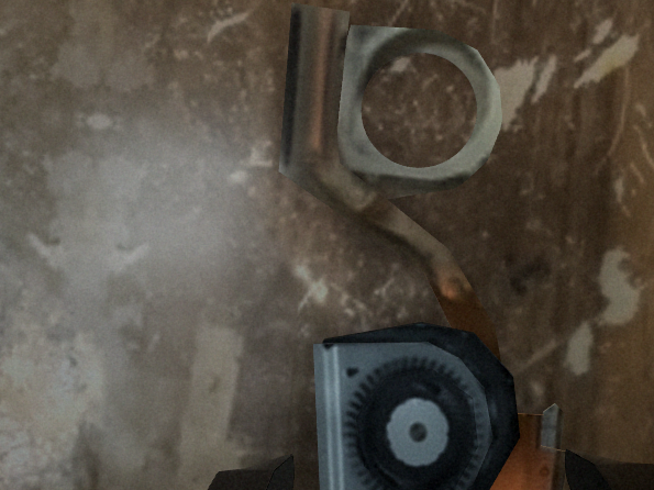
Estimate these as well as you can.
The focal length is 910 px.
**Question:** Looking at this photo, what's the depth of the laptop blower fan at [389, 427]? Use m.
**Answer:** 0.248m

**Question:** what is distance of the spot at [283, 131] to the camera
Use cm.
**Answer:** 25.1cm

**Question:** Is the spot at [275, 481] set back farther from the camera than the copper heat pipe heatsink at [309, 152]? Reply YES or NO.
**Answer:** NO

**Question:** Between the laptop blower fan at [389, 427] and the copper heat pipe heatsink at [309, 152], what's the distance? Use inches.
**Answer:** 3.1in

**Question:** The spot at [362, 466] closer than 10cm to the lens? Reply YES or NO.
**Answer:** NO

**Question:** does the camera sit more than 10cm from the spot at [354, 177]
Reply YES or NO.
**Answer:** YES

